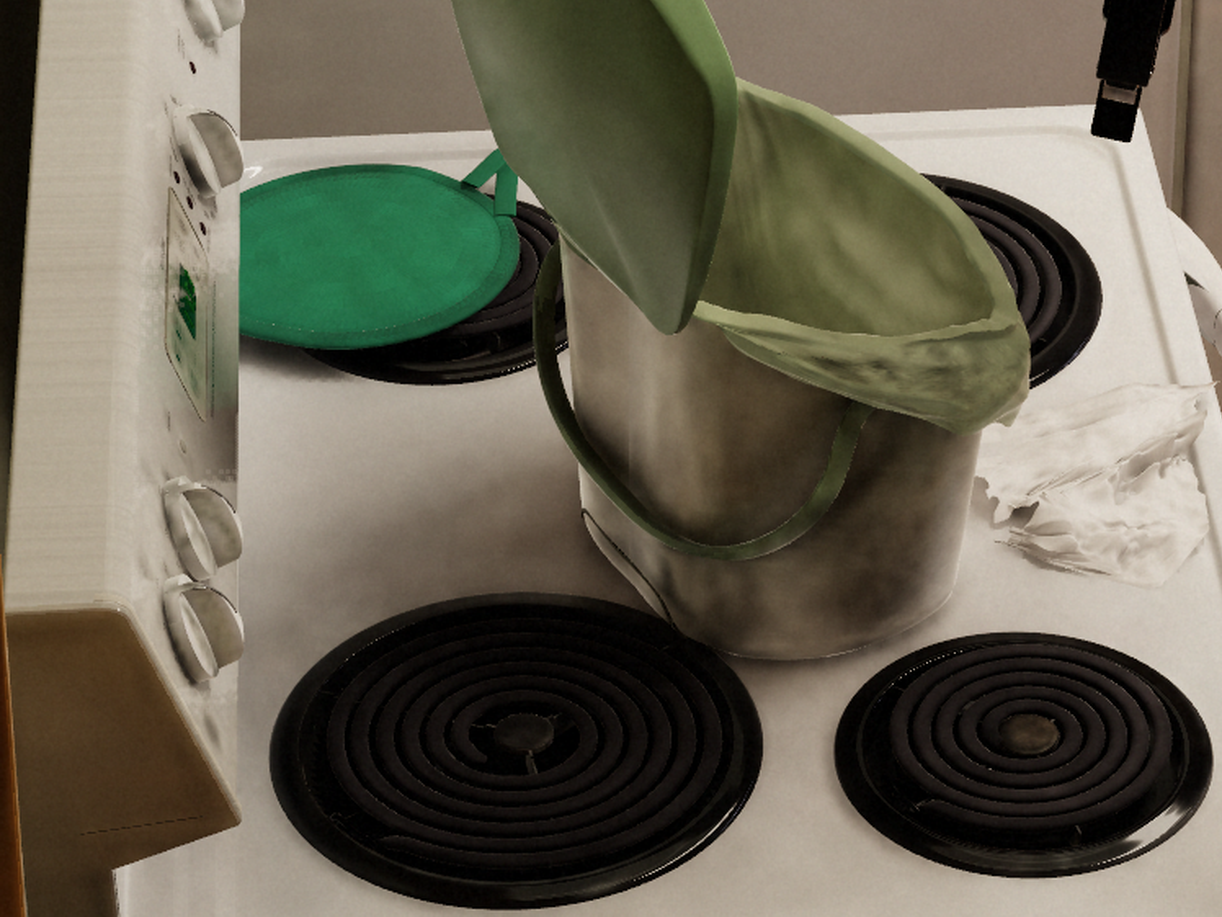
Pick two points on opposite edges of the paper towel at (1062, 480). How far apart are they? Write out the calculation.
Actual span ~ 12.0 cm
Edges: (978, 477), (1197, 487)
Span in pixels = sqrt((1197 - 978)**2 + (487 - 477)**2) = 219 px
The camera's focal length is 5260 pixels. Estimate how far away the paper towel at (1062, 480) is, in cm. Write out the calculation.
Depth = focal length * actual span / span in pixels = 5260 * 12.0 / 219 = 288.2 cm
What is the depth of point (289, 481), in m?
2.86
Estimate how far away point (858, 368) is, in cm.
259.7
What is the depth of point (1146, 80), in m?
2.63
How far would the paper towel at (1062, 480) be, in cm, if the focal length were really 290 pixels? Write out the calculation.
Depth = focal length * actual span / span in pixels = 290 * 12.0 / 219 = 15.9 cm
